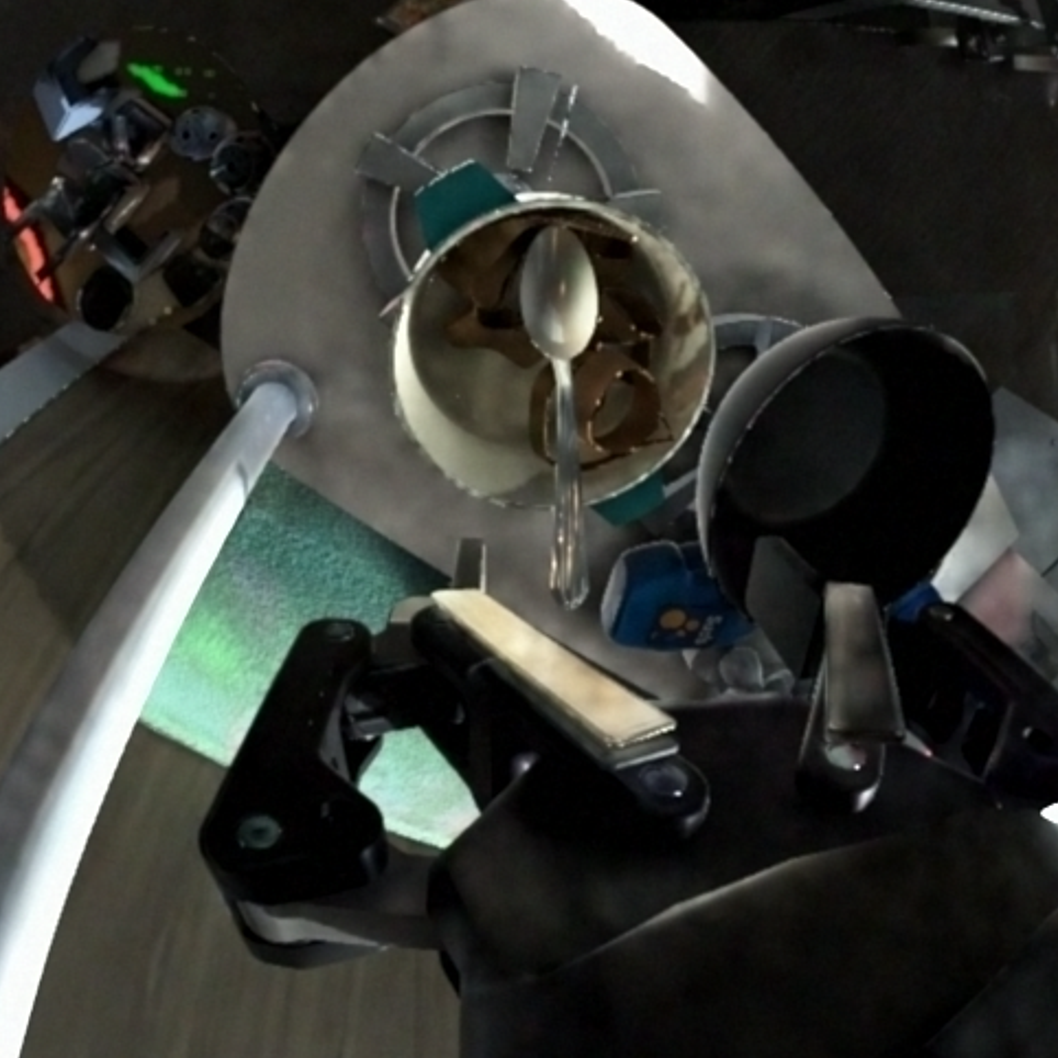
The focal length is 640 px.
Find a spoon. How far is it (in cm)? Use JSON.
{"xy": [556, 317], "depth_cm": 24.9}
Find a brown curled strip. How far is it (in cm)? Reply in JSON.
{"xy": [508, 233], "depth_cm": 23.5}
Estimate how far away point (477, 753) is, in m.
0.099
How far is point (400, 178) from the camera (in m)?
0.249
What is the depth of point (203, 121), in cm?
62.0
